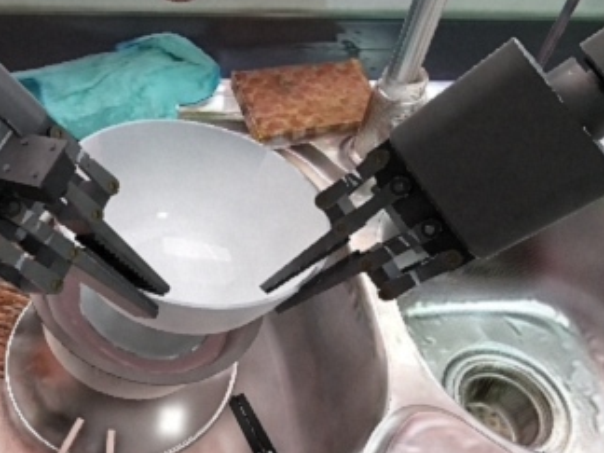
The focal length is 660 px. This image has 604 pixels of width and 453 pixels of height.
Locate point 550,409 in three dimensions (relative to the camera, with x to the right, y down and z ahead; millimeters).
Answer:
(223, 166, 669)

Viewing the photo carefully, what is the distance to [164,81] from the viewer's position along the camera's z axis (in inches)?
22.79

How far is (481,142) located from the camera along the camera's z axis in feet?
1.173

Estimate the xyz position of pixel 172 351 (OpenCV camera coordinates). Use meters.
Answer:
(-0.104, 0.098, 0.520)

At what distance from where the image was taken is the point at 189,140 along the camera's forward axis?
535 millimetres

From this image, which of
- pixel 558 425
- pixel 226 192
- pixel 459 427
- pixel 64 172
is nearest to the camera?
pixel 64 172

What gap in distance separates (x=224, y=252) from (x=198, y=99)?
150 mm

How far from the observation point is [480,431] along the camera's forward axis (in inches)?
17.70

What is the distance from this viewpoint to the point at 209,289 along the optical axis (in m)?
0.508

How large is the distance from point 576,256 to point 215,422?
0.378m

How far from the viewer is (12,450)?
531 millimetres

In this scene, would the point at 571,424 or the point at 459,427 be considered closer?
the point at 459,427

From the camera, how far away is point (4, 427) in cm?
54.1

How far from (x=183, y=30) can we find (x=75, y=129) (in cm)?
19.3

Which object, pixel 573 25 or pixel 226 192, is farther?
pixel 573 25

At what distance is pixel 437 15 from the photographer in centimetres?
47.4

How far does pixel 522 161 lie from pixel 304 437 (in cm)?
33.5

